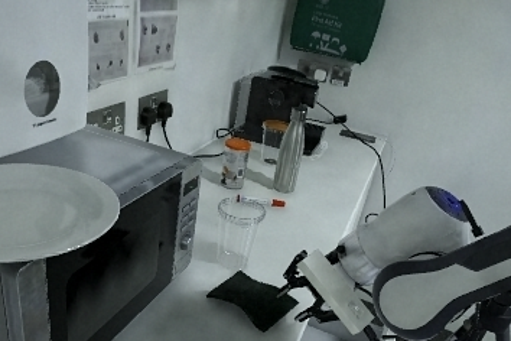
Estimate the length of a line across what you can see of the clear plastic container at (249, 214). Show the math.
Actual span ~ 15.3 cm
Edge pixels: (241, 198), (241, 268)
Span in the image = 268 - 198 = 70 px
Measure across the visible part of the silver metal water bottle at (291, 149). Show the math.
Actual span ~ 21.5 cm
Edge pixels: (282, 193), (297, 121)
Span in the image = sqrt((297 - 282)**2 + (193 - 121)**2) = 74 px
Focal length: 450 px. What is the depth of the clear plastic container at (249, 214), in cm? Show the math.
Depth = focal length * actual span / span in the image = 450 * 15.3 / 70 = 98.4 cm
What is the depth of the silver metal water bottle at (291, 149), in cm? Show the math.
Depth = focal length * actual span / span in the image = 450 * 21.5 / 74 = 130.7 cm
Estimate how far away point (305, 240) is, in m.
1.139
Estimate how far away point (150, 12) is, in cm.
107.2
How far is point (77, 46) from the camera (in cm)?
70.3
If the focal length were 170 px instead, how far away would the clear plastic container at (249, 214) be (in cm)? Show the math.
Depth = focal length * actual span / span in the image = 170 * 15.3 / 70 = 37.2 cm
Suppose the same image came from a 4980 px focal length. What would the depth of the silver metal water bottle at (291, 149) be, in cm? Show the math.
Depth = focal length * actual span / span in the image = 4980 * 21.5 / 74 = 1446.9 cm
